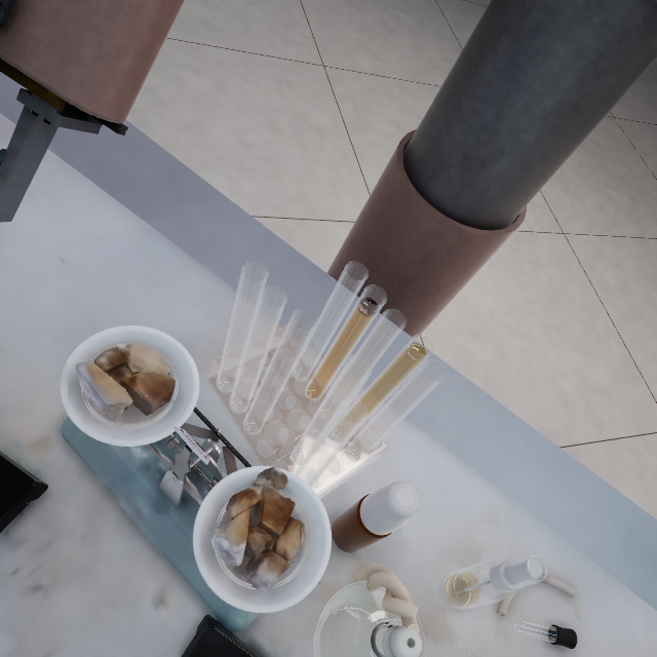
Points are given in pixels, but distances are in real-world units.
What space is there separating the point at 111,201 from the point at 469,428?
41.6 cm

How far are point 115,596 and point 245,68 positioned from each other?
6.497 ft

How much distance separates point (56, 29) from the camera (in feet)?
0.895

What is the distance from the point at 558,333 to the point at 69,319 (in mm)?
1670

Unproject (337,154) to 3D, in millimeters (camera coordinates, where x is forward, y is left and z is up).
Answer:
(1925, -30, 598)

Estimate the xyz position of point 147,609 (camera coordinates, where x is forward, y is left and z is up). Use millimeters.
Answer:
(377, 122, -189)

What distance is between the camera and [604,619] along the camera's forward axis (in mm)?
489

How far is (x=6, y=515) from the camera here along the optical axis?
369 mm

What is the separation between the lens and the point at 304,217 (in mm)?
1711

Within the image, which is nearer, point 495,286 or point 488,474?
point 488,474

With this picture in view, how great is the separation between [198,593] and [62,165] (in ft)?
1.363

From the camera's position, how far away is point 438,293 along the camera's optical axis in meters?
0.726

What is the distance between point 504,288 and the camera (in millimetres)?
1851

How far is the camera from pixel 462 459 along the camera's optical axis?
1.728 feet

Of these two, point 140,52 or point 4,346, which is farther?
point 4,346

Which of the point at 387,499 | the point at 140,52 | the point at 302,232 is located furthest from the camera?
the point at 302,232

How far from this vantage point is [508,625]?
0.457 meters
